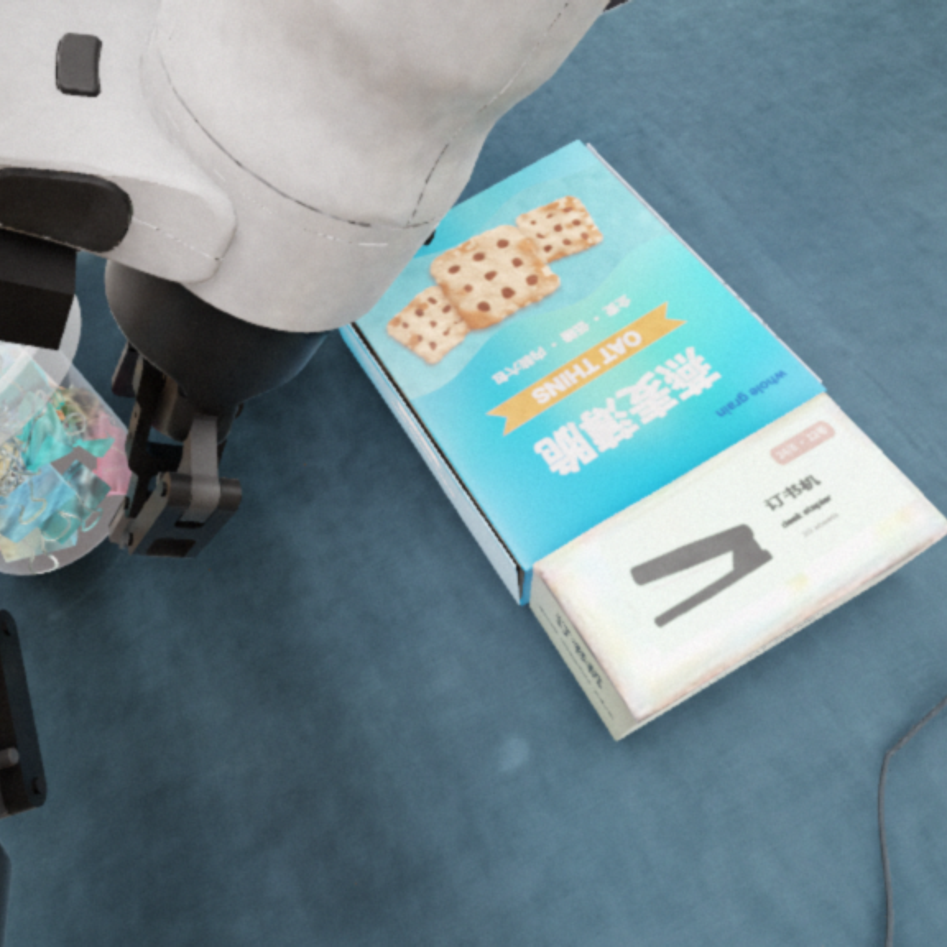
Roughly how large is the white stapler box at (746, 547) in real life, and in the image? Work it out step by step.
Physical size ~ 13.3 cm
Edge pixels: (564, 659), (890, 460)
Size in pixels = sqrt((890 - 564)**2 + (659 - 460)**2) = 382 px
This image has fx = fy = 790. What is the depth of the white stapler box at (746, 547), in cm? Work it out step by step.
Depth = focal length * physical size / size in pixels = 790 * 13.3 / 382 = 27.5 cm
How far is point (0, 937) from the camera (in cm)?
16.2
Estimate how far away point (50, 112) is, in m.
0.184
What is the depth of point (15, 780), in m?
0.228
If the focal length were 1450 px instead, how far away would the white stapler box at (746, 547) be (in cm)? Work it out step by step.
Depth = focal length * physical size / size in pixels = 1450 * 13.3 / 382 = 50.5 cm
